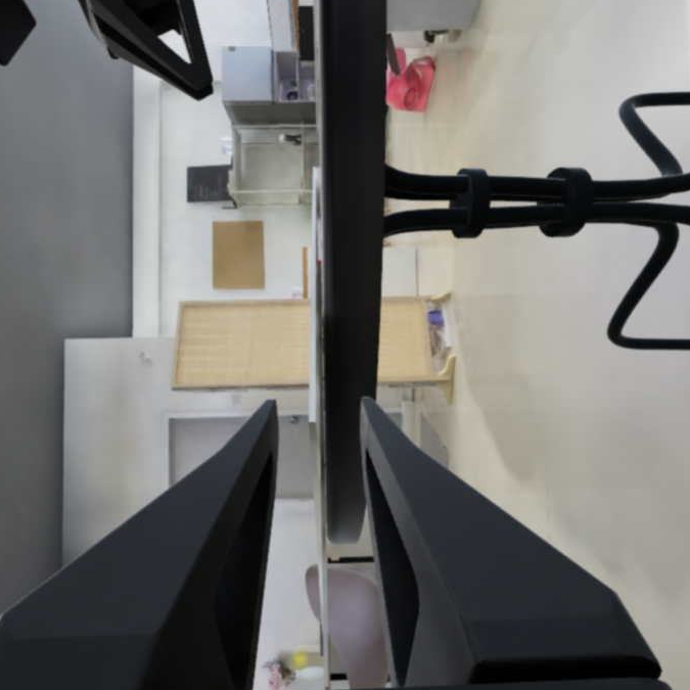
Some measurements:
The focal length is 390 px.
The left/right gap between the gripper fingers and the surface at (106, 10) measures 13.1 centimetres left.
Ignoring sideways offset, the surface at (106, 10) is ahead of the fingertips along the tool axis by 21.9 centimetres.
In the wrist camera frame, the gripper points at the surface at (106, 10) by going up.
